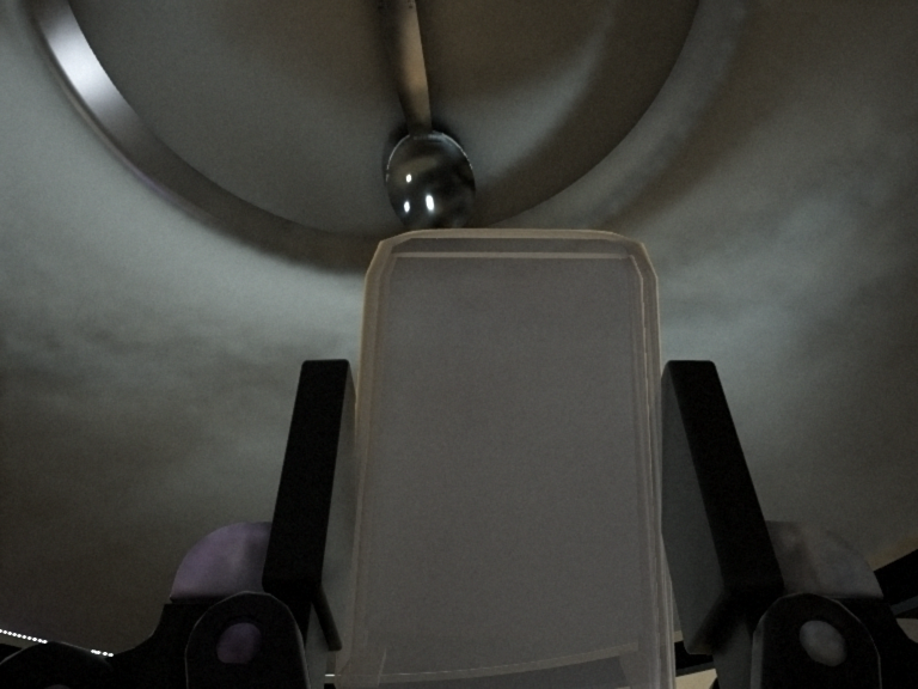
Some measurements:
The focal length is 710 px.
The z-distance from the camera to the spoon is 10.3in.
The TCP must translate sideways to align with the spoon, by 0.6in left.
